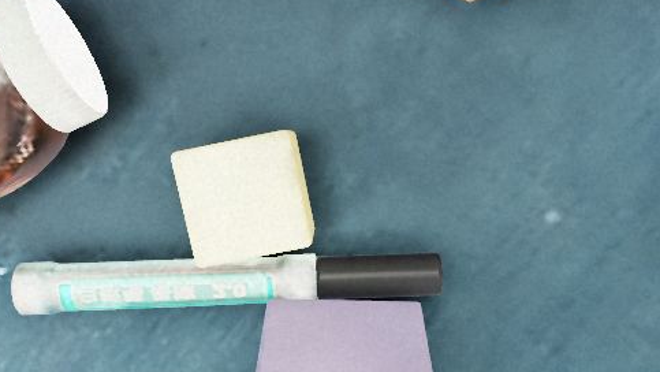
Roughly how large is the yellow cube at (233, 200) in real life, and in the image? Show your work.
Actual size: about 3.8 cm
Endpoints: (183, 211), (306, 186)
Size in the image = sqrt((306 - 183)^2 + (211 - 186)^2) = 126 px
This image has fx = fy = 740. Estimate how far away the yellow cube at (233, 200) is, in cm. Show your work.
Distance = focal length * actual size / size in the image = 740 * 3.8 / 126 = 22.3 cm
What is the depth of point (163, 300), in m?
0.239
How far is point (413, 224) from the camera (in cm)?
25.1
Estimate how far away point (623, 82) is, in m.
0.242
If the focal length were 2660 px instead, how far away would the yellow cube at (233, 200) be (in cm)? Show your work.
Distance = focal length * actual size / size in the image = 2660 * 3.8 / 126 = 80.2 cm
